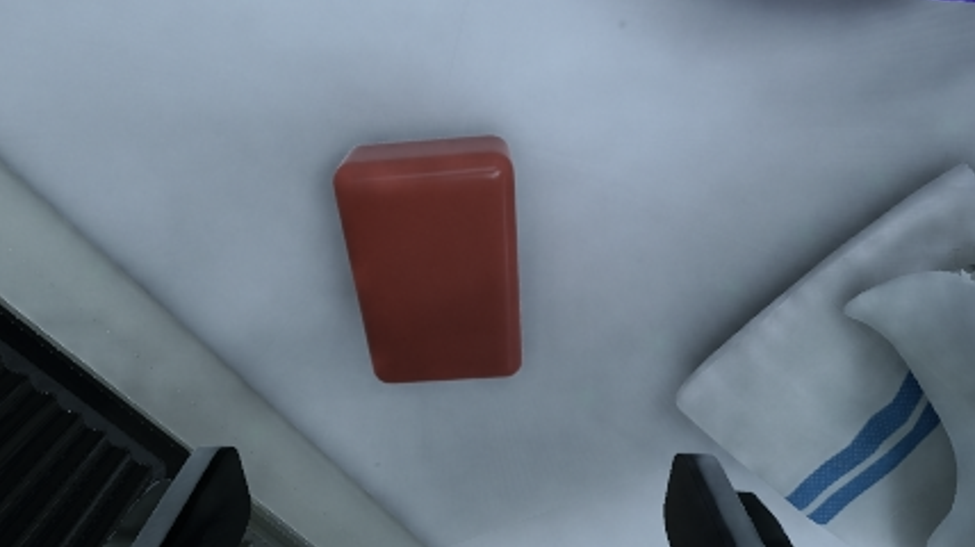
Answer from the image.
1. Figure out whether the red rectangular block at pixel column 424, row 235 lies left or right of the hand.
left
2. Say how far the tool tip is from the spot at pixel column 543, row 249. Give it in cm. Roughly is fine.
12 cm
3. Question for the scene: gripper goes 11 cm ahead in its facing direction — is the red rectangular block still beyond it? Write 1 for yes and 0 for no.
0
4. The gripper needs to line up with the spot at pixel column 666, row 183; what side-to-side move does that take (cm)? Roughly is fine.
right by 8 cm
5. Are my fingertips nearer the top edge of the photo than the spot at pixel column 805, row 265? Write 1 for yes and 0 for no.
0
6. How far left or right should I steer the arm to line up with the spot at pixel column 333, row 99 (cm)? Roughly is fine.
left by 5 cm
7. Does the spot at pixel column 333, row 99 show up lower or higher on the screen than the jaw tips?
higher
